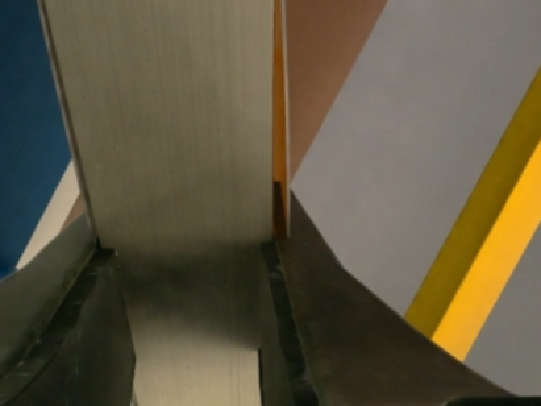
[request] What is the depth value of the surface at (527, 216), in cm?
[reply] 43.5 cm
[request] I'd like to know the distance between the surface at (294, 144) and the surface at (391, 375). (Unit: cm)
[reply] 46.1 cm
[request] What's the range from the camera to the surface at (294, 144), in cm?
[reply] 53.9 cm
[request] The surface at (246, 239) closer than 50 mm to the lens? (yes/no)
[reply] no
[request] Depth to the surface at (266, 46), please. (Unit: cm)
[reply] 9.1 cm
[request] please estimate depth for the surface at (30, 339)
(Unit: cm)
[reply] 9.0 cm
